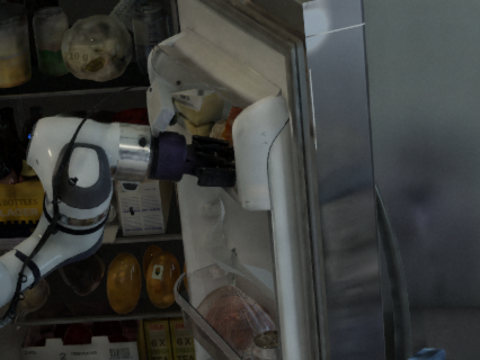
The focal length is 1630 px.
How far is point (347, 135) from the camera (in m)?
2.415
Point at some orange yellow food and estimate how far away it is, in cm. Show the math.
Location: (129, 282)
Opposite edges: (123, 252), (123, 313)
Size in pixels = 313 − 252 = 61 px
Real size ≈ 12.5 cm
Distance from the camera = focal length × real size ÷ size in pixels = 1630 × 12.5 ÷ 61 = 334.0 cm
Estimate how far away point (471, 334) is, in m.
3.607
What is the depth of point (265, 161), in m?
2.410
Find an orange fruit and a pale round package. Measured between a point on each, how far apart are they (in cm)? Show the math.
Orange fruit: pixel (163, 277), depth ≈ 318.5 cm
Pale round package: pixel (80, 46), depth ≈ 297.1 cm
Offset across the image ≈ 45.6 cm
Depth offset = 318.5 − 297.1 = 21.4 cm
Total distance = √(offset across the image² + depth offset²) = √(45.6² + 21.4²) = 50.4 cm
